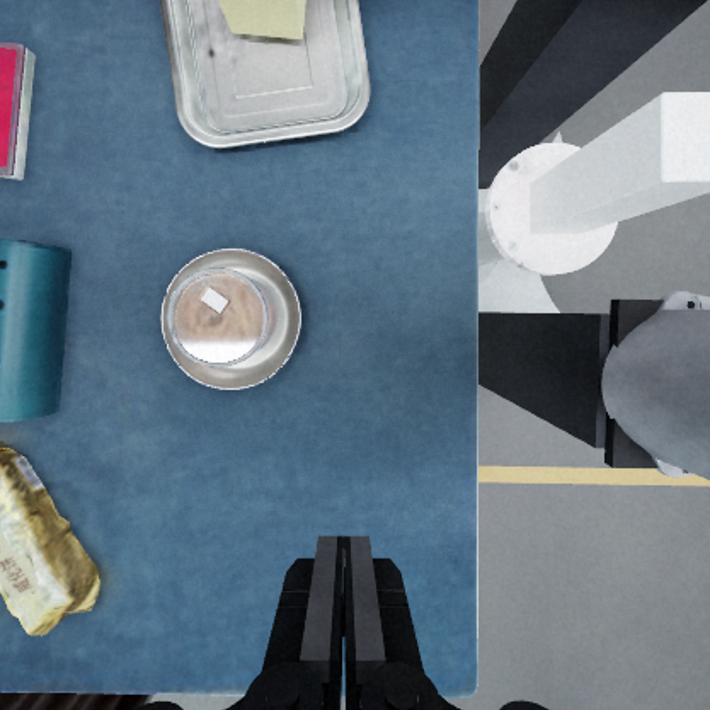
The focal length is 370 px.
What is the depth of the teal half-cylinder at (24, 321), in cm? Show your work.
Actual size ≈ 16.4 cm
Edges: (17, 420), (30, 242)
Size in the image = sqrt((30 - 17)^2 + (420 - 242)^2) = 178 px
Distance from the camera = focal length * actual size / size in the image = 370 * 16.4 / 178 = 34.1 cm
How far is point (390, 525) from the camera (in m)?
0.383
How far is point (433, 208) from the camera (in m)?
0.378
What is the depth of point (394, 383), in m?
0.380
